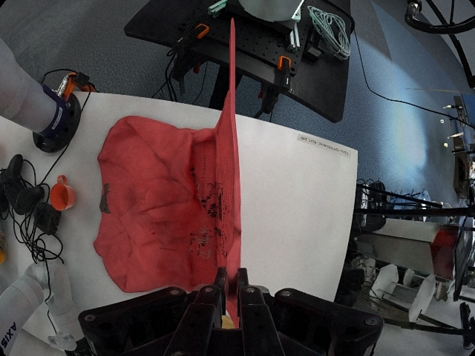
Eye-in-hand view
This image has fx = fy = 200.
fingertips to the orange-red cup ... 0.44 metres.
